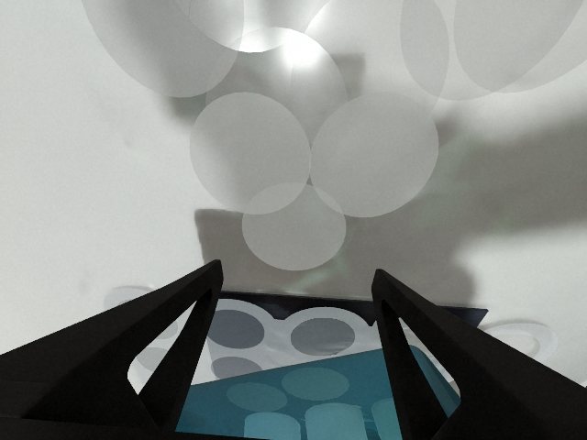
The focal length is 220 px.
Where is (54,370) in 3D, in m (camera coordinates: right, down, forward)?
(-0.045, 0.029, 0.043)

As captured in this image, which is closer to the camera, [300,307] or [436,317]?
[436,317]

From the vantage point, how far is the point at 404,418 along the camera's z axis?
0.080 meters

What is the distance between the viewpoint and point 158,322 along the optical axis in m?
0.067

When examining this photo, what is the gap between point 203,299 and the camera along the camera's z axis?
0.103 metres

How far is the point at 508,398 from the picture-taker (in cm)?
4.3

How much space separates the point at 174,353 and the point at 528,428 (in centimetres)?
10.3

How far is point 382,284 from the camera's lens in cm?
10.2

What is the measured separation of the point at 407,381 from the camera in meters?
0.084

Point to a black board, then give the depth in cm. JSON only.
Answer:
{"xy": [271, 303], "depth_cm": 16.7}

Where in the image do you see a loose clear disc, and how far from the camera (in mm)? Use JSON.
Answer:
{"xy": [293, 242], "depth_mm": 138}

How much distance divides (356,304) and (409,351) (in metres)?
0.073

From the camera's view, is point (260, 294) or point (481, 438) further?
point (260, 294)

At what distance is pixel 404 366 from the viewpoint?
0.087 m

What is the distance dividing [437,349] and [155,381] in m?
0.097

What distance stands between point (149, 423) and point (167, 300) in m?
0.036

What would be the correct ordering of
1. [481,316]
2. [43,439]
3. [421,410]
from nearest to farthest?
1. [43,439]
2. [421,410]
3. [481,316]

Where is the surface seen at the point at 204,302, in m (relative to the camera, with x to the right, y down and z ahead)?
(-0.041, 0.038, 0.103)

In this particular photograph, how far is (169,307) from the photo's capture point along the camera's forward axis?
0.072 meters
